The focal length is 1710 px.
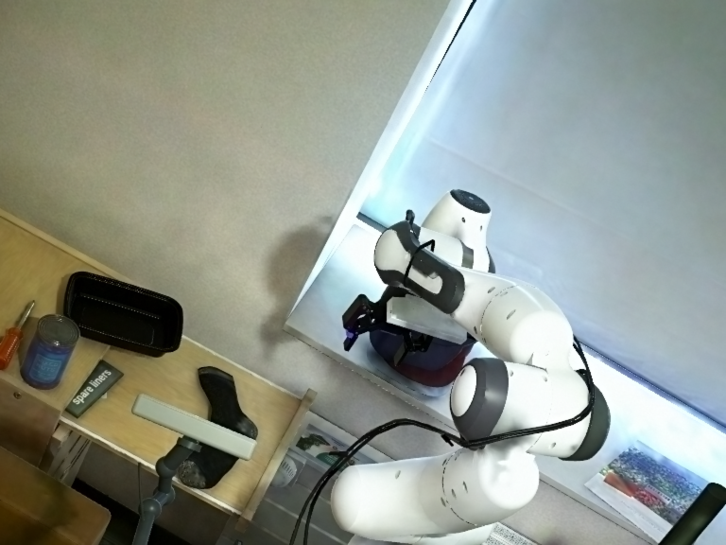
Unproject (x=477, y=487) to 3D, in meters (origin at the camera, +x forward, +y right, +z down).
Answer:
(2.242, 0.150, 0.282)

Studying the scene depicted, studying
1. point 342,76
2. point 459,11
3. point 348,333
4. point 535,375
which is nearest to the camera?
point 535,375

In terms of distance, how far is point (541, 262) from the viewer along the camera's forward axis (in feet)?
11.389

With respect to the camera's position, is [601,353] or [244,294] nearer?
[244,294]

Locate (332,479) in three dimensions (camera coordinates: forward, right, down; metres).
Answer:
(3.291, -0.059, 0.397)

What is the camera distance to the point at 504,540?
3.330 m

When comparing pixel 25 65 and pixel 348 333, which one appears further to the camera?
pixel 25 65

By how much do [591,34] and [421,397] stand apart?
0.757 meters

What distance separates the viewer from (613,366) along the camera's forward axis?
353.2 centimetres

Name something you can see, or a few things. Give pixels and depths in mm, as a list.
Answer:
- blue can (43, 357): 2916 mm
- black container (128, 316): 3186 mm

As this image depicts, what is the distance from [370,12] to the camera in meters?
2.911

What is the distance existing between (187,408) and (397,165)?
0.699 metres

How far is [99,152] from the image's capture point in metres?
3.245

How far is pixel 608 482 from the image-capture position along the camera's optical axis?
10.857 feet

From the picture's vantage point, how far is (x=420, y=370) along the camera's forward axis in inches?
128.36

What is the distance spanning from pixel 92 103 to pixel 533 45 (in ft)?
2.748

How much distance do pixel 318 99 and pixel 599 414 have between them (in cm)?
101.1

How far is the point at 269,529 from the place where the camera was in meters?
3.409
